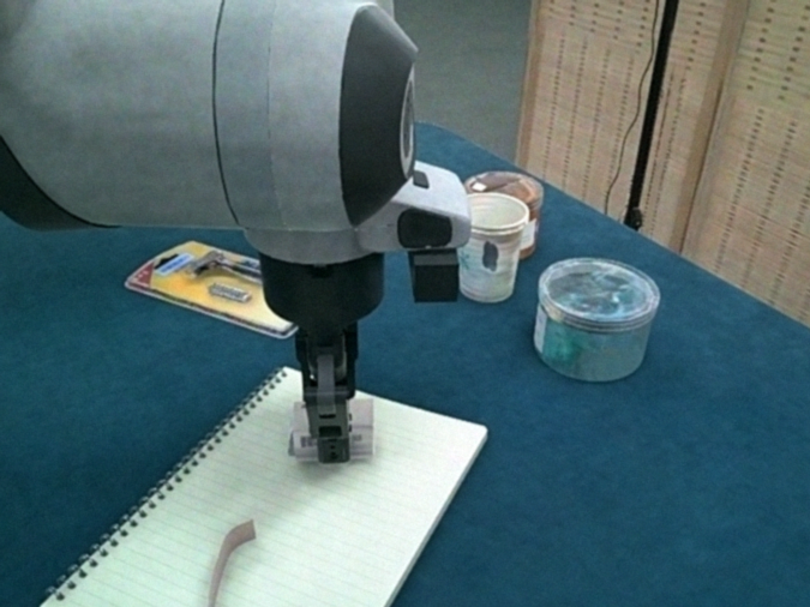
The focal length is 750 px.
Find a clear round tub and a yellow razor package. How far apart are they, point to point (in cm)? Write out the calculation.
Clear round tub: at (619, 360), depth ≈ 62.7 cm
Yellow razor package: at (187, 284), depth ≈ 72.5 cm
Difference in the image plane ≈ 40.5 cm
Depth difference = 72.5 - 62.7 = 9.8 cm
Total distance = √(difference in the image plane² + depth difference²) = √(40.5² + 9.8²) = 41.7 cm
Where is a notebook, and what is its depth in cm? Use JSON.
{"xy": [305, 532], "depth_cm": 48.6}
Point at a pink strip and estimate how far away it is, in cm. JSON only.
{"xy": [234, 534], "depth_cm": 46.6}
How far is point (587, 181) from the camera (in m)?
1.54
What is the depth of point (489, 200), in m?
0.73
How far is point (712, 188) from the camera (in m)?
1.32
